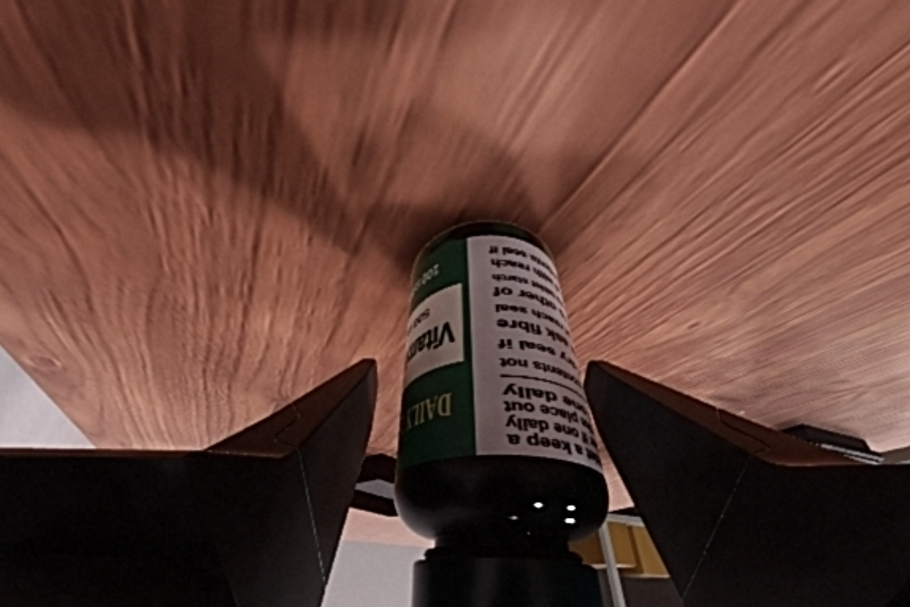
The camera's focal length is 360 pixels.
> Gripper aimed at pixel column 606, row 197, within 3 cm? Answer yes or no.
No
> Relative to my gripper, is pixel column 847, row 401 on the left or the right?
Right
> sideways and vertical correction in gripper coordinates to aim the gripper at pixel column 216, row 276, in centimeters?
Left by 9.8 cm / up by 2.0 cm
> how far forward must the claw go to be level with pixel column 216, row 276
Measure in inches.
1.5 in
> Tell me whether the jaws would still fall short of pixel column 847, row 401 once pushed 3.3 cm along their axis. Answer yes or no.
Yes
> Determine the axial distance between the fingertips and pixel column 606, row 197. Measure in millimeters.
18 mm
